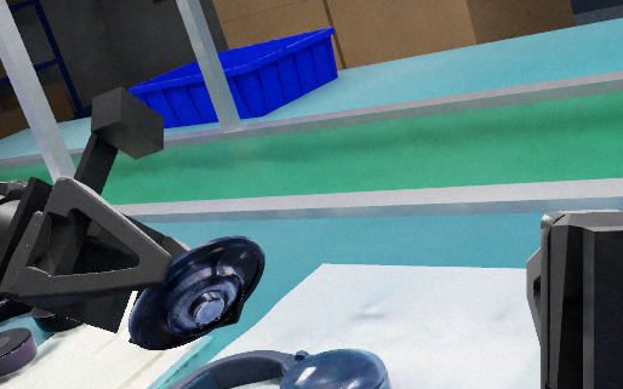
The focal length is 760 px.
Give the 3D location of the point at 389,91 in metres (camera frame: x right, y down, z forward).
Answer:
(0.155, -0.205, 1.504)

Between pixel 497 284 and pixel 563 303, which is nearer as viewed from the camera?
pixel 563 303

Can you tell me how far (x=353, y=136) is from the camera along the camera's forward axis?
49.88 inches

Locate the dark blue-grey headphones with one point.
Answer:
[324,384]

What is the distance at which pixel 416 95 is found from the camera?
139.9 centimetres

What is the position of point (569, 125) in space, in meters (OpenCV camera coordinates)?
(0.331, -0.089, 0.973)

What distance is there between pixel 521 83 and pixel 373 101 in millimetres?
316

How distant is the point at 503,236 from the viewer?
28.16 inches

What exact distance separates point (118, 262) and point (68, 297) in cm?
9.5

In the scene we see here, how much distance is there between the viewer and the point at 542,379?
201 millimetres

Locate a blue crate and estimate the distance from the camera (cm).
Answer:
(259, 89), 165.2 cm

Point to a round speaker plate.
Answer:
[228,281]

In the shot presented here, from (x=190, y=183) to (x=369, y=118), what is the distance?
32.8 cm

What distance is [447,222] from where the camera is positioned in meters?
0.790

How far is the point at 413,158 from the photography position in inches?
41.22

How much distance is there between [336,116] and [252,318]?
705 mm

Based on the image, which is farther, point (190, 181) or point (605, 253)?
point (190, 181)

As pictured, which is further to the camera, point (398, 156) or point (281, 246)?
point (398, 156)

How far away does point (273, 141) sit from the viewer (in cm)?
142.0

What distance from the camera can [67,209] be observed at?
389 millimetres
